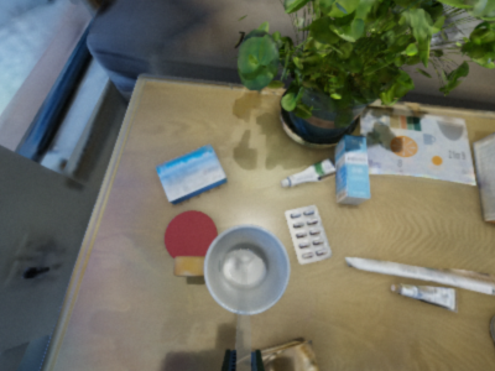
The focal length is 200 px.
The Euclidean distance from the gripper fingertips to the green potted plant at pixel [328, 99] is 31.9 cm.
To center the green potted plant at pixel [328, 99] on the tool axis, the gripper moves 11.8 cm to the right and 27.6 cm up.
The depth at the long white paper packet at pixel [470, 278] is 32.8 cm.
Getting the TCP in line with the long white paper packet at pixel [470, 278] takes 36.3 cm to the right and 1.8 cm up.
